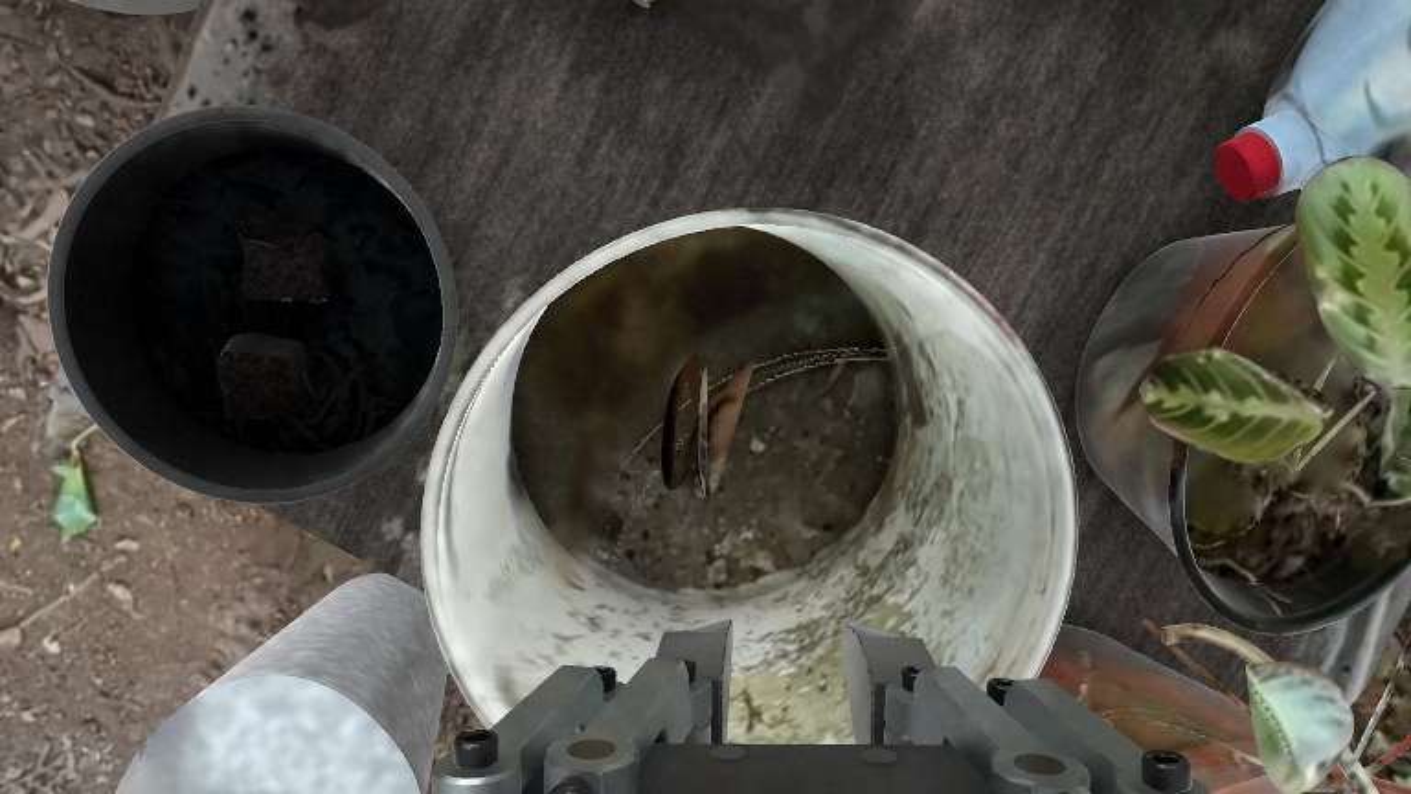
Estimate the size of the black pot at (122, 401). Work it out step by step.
Real span ≈ 14.4 cm
Edges: (104, 157), (399, 451)
Span in the image = √((399 − 104)² + (451 − 157)²) = 416 px
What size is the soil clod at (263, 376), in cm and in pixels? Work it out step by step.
Real span ≈ 3.4 cm
Edges: (256, 332), (270, 415)
Span in the image = √((270 − 256)² + (415 − 332)²) = 84 px
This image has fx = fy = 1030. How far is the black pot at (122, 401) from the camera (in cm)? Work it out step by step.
Distance from the camera = focal length × real span ÷ span in the image = 1030 × 14.4 ÷ 416 = 35.7 cm
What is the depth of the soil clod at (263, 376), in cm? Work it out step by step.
Distance from the camera = focal length × real span ÷ span in the image = 1030 × 3.4 ÷ 84 = 41.7 cm
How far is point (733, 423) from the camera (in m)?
0.47
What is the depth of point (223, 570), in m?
1.18
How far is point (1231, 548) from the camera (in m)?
0.45
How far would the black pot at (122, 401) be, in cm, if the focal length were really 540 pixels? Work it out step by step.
Distance from the camera = focal length × real span ÷ span in the image = 540 × 14.4 ÷ 416 = 18.7 cm
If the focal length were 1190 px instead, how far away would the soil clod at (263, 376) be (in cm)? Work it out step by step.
Distance from the camera = focal length × real span ÷ span in the image = 1190 × 3.4 ÷ 84 = 48.2 cm
